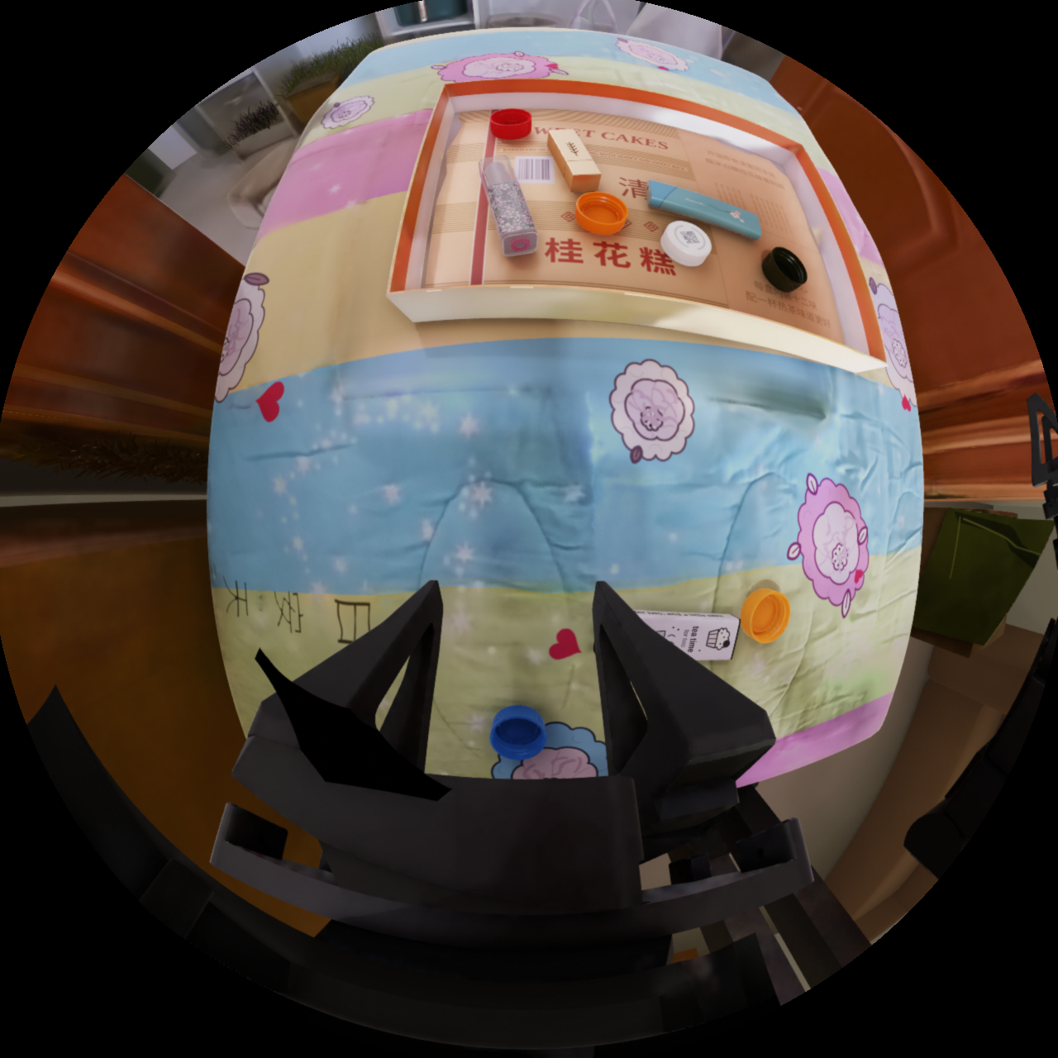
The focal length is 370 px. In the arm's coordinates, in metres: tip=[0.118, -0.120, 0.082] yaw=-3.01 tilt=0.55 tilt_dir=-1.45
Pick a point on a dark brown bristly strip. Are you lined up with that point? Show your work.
Dark brown bristly strip: pixel (135, 456)
Where the gripper would land: (519, 566)
Gap right in the image ≈ -0.241 m
Gap up in the image ≈ 0.067 m
Image right, in the arm's axes = (cos(yaw), sin(yaw)) = (cos(-3.01), sin(-3.01)) = (-0.991, -0.131)
Image up, in the arm's axes = (-sin(yaw), cos(yaw)) = (0.131, -0.991)
Move = gap right × image right + gap up × image up = -0.241 × (-0.991, -0.131) + 0.067 × (0.131, -0.991) = (0.248, -0.035) m
New position = tip + move = (0.118, -0.120) + (0.248, -0.035) = (0.366, -0.155) m
Length of the move = √(0.248² + (-0.035)²) = 0.250 m
Lined up (within 0.02 m)? 0.250 ≥ 0.02, so no
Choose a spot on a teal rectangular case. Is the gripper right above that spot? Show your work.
Teal rectangular case: pixel (738, 217)
Where the gripper would land: (519, 566)
Gap right in the image ≈ 0.144 m
Gap up in the image ≈ 0.227 m
Image right, in the arm's axes = (cos(yaw), sin(yaw)) = (cos(-3.01), sin(-3.01)) = (-0.991, -0.131)
Image up, in the arm's axes = (-sin(yaw), cos(yaw)) = (0.131, -0.991)
Move = gap right × image right + gap up × image up = 0.144 × (-0.991, -0.131) + 0.227 × (0.131, -0.991) = (-0.113, -0.244) m
New position = tip + move = (0.118, -0.120) + (-0.113, -0.244) = (0.005, -0.364) m
Length of the move = √((-0.113)² + (-0.244)²) = 0.269 m
Lined up (within 0.02 m)? 0.269 ≥ 0.02, so no
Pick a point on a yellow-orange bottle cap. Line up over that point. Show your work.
Yellow-orange bottle cap: pixel (762, 607)
Where the gripper would land: (519, 566)
Gap right in the image ≈ 0.143 m
Gap up in the image ≈ -0.027 m
Image right, in the arm's axes = (cos(yaw), sin(yaw)) = (cos(-3.01), sin(-3.01)) = (-0.991, -0.131)
Image up, in the arm's axes = (-sin(yaw), cos(yaw)) = (0.131, -0.991)
Move = gap right × image right + gap up × image up = 0.143 × (-0.991, -0.131) + (-0.027) × (0.131, -0.991) = (-0.145, 0.008) m
New position = tip + move = (0.118, -0.120) + (-0.145, 0.008) = (-0.027, -0.112) m
Length of the move = √((-0.145)² + 0.008²) = 0.145 m
Lined up to begin with (within 0.02 m)? 0.145 ≥ 0.02, so no
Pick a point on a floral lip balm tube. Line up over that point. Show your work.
Floral lip balm tube: pixel (508, 205)
Where the gripper would land: (519, 566)
Gap right in the image ≈ -0.006 m
Gap up in the image ≈ 0.198 m
Image right, in the arm's axes = (cos(yaw), sin(yaw)) = (cos(-3.01), sin(-3.01)) = (-0.991, -0.131)
Image up, in the arm's axes = (-sin(yaw), cos(yaw)) = (0.131, -0.991)
Move = gap right × image right + gap up × image up = -0.006 × (-0.991, -0.131) + 0.198 × (0.131, -0.991) = (0.032, -0.195) m
New position = tip + move = (0.118, -0.120) + (0.032, -0.195) = (0.150, -0.315) m
Length of the move = √(0.032² + (-0.195)²) = 0.198 m
Lined up to begin with (within 0.02 m)? 0.198 ≥ 0.02, so no
